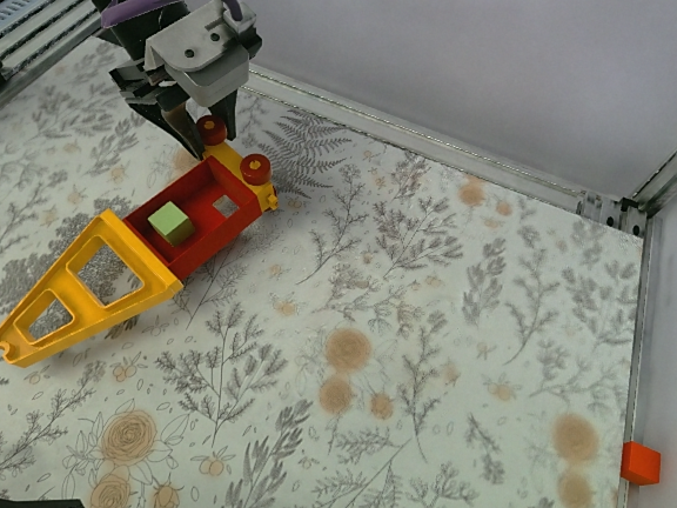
depth of the small green block near <176, 231> ... 0.413 metres
the red open box near <212, 227> camera distance ... 0.437 metres
estimated 3D distance, the small red orange block near <647, 463> to the yellow toy trestle near <79, 293> ... 0.475 metres
front-most of the yellow toy trestle near <79, 293>, the point at <420, 72> ... The yellow toy trestle near <79, 293>
estimated depth of the small red orange block near <647, 463> ... 0.360 metres
dist the small green block near <176, 231> to the red open box near <212, 227> ... 0.035 metres
depth order the point at <474, 133> vs the point at <339, 348> - farther ... The point at <474, 133>
